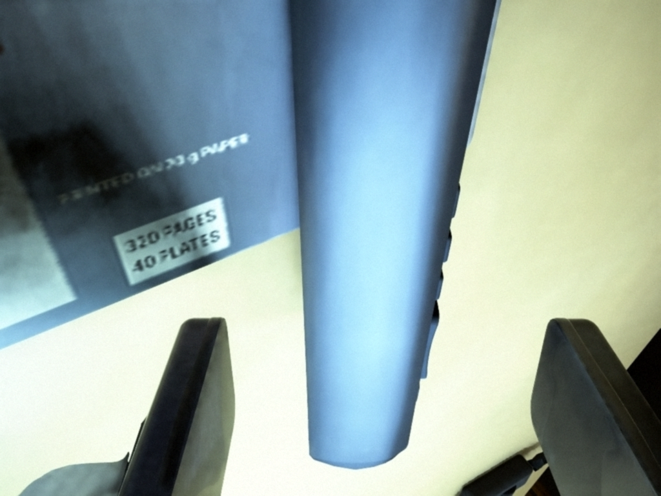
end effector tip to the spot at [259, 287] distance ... 5.8 centimetres
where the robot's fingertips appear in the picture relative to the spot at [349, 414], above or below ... above
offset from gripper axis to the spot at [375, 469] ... 1.1 centimetres right / 15.4 centimetres down
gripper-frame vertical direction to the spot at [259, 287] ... down
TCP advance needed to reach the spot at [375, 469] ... 10.8 centimetres
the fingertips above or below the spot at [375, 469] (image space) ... above
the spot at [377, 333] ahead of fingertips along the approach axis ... 0.5 centimetres
